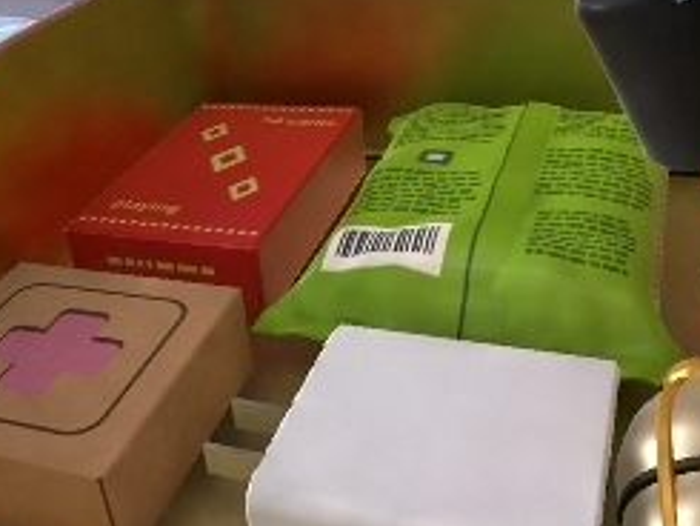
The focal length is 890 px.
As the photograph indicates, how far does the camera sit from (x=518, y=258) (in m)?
0.184

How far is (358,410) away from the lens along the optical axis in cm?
14.7

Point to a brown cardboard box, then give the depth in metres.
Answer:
[147, 367], 0.167 metres

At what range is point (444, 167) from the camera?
0.730ft

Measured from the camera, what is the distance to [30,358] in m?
0.171

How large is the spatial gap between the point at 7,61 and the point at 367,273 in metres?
0.100

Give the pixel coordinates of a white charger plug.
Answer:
(464, 513)

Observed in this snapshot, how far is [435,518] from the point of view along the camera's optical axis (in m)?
0.126

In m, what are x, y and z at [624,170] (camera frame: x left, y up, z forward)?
(-0.062, 0.021, 0.215)

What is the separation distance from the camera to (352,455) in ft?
0.452

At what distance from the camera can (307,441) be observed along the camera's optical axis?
0.141 meters

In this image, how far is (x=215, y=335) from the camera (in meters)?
0.178

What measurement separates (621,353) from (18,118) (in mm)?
146

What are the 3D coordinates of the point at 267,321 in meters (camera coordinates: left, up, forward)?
(0.018, -0.013, 0.192)
